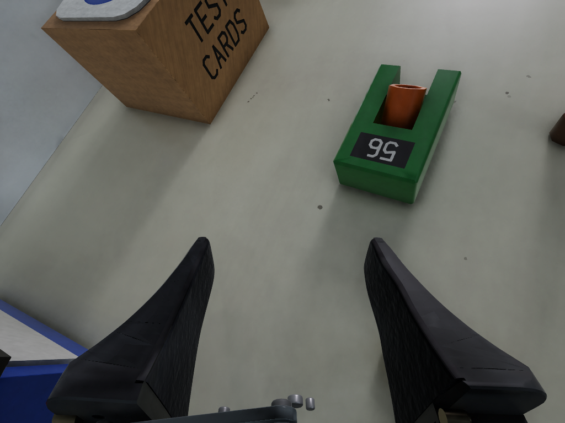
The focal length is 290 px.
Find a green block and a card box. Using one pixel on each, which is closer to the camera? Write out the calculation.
Green block: pixel (377, 155), depth ≈ 19.0 cm
Card box: pixel (197, 39), depth ≈ 25.8 cm
Depths: 19.0 < 25.8
Answer: green block
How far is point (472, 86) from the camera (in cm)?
22.5
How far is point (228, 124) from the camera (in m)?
0.29
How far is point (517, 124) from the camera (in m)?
0.20
